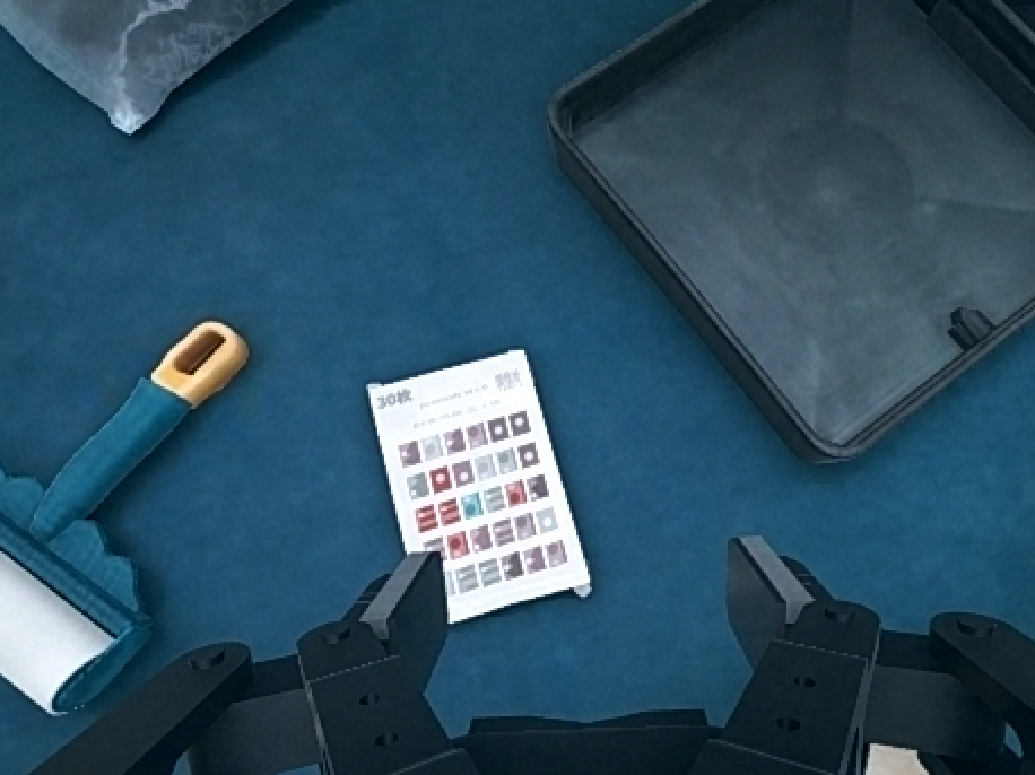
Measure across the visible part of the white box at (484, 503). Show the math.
Real size ~ 14.2 cm
Edges: (452, 368), (508, 603)
Apparent size = sqrt((508 - 452)**2 + (603 - 368)**2) = 242 px
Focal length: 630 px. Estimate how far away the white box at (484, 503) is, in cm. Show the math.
Depth = focal length * real size / apparent size = 630 * 14.2 / 242 = 37.0 cm
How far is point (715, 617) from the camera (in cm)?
36.9
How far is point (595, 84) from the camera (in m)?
0.394
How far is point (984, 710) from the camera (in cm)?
9.4
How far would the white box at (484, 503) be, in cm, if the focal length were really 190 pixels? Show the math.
Depth = focal length * real size / apparent size = 190 * 14.2 / 242 = 11.1 cm
